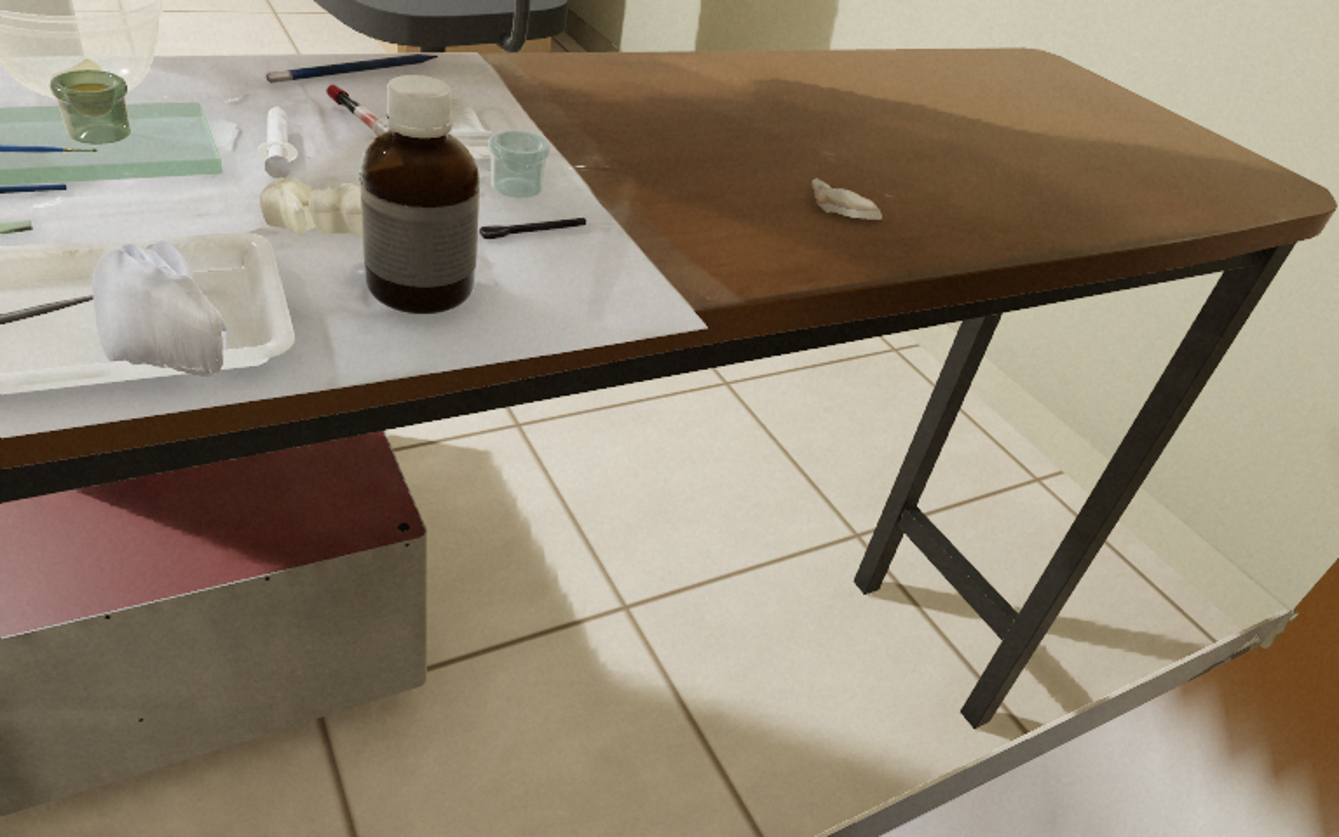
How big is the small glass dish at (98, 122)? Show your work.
Physical span ≈ 4.3 cm
Edge pixels: (86, 70), (92, 144)
Apparent span = √((92 - 86)² + (144 - 70)²) = 74 px
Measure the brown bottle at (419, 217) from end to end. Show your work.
Physical span ≈ 8.3 cm
Edge pixels: (419, 138), (419, 315)
Apparent span = 315 - 138 = 177 px
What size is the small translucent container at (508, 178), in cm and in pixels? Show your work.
Physical span ≈ 4.3 cm
Edge pixels: (518, 131), (518, 198)
Apparent span = 198 - 131 = 67 px
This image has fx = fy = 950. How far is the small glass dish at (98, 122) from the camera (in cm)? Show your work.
Depth = focal length × physical span / apparent span = 950 × 4.3 / 74 = 55.2 cm
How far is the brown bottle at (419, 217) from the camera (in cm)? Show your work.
Depth = focal length × physical span / apparent span = 950 × 8.3 / 177 = 44.5 cm
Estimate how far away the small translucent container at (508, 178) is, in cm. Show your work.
Depth = focal length × physical span / apparent span = 950 × 4.3 / 67 = 61.0 cm
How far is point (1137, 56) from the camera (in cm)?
147.4
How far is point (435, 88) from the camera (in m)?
0.414
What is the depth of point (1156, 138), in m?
0.866
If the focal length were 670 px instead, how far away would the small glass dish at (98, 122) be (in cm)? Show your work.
Depth = focal length × physical span / apparent span = 670 × 4.3 / 74 = 38.9 cm
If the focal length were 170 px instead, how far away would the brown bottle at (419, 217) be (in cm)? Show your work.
Depth = focal length × physical span / apparent span = 170 × 8.3 / 177 = 8.0 cm
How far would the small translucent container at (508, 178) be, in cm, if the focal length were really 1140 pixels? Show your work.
Depth = focal length × physical span / apparent span = 1140 × 4.3 / 67 = 73.2 cm
